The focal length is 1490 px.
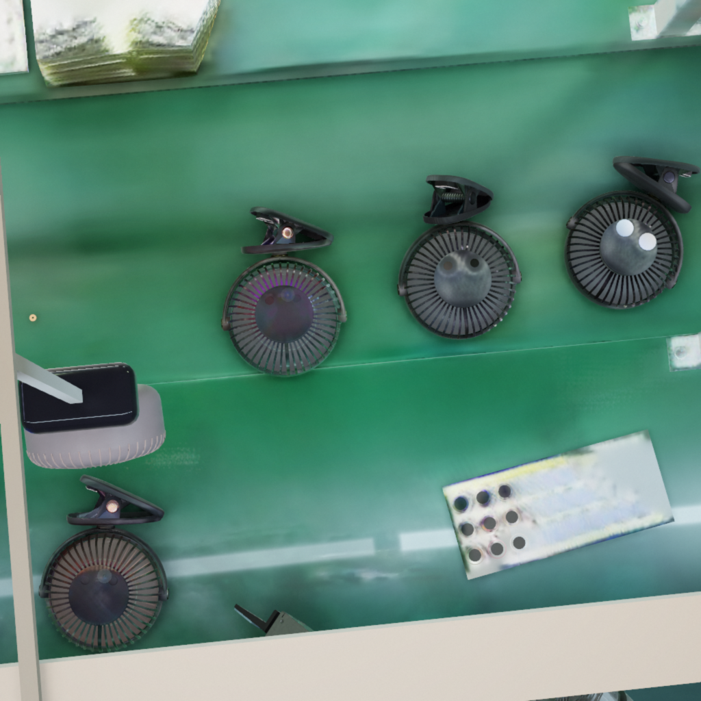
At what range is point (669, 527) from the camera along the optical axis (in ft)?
6.389

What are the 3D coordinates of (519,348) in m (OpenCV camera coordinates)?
(0.224, -0.002, 1.969)

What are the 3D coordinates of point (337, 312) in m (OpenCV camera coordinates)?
(-0.016, -0.049, 1.929)

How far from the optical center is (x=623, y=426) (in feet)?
6.425

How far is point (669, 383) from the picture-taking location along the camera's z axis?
1967 mm

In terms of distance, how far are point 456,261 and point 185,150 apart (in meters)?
0.393

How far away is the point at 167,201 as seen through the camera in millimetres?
1968

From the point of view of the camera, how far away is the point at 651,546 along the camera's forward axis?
1.944 metres

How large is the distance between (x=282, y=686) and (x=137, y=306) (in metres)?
0.994

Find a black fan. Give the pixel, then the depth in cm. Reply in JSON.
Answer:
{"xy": [623, 241], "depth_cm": 192.0}

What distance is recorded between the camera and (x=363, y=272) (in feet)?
6.463

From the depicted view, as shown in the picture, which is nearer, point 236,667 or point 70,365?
point 236,667

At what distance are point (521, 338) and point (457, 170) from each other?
0.240 m

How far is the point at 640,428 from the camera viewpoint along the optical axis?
1.959 metres

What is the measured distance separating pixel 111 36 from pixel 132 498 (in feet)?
1.937

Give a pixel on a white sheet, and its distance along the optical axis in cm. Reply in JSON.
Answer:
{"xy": [574, 507], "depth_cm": 194.2}

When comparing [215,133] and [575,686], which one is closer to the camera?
[575,686]

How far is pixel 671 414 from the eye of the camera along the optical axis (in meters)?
1.963
